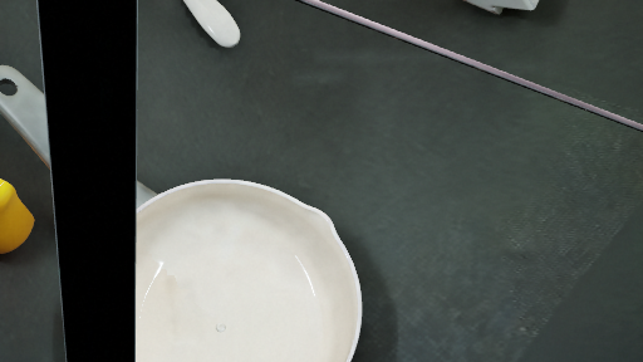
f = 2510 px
- From where the camera sits, does point x=96, y=321 lie nearer than point x=231, y=77?
= yes
- Please estimate how far point x=161, y=58 lies from the white toy utensil at x=205, y=13. (Unit: cm)
= 2.9
- Let me know the depth of the white toy utensil at x=205, y=13. (Unit: cm)
= 114.2
- How far does point x=374, y=86 lie from the point of view of this shot? (Unit: cm)
= 114.4
- At what distance from the camera does point x=593, y=25 appear? (Unit: cm)
= 116.3
- Give me the depth of point x=161, y=58. (Unit: cm)
= 114.0
- Estimate the distance between the camera and point x=459, y=79. (Unit: cm)
= 114.8
- What depth does the camera see point x=153, y=185 at? (Unit: cm)
= 111.8
